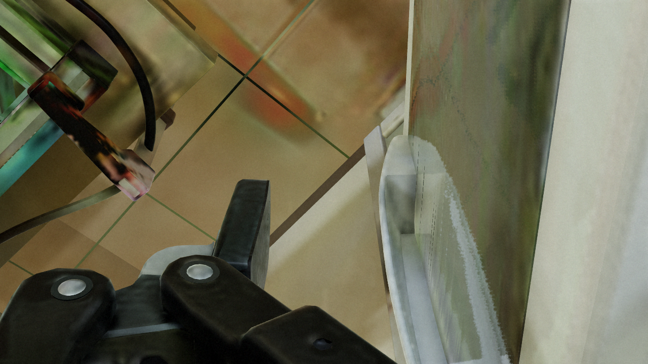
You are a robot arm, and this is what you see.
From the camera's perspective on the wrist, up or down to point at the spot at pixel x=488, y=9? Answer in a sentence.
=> In my own camera frame, to point at the spot at pixel x=488, y=9 I have to go up.
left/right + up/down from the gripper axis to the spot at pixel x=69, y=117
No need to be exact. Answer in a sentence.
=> To line the gripper up with the spot at pixel x=69, y=117 in its own frame, it should move 23 cm left and 10 cm down.
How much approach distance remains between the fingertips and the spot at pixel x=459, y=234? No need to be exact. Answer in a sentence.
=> Only counting the approach direction, the spot at pixel x=459, y=234 is forward of the fingertip plane by 7 cm.
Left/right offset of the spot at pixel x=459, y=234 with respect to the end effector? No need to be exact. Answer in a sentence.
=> Taken left-right from the claw, the spot at pixel x=459, y=234 is located 2 cm right.
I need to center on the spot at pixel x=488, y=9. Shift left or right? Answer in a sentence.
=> To reach the spot at pixel x=488, y=9, the hand has to go right.
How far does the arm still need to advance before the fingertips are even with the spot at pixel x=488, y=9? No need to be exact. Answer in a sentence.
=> Depth-wise, along the approach, the spot at pixel x=488, y=9 lies in front of the fingers by 5 cm.
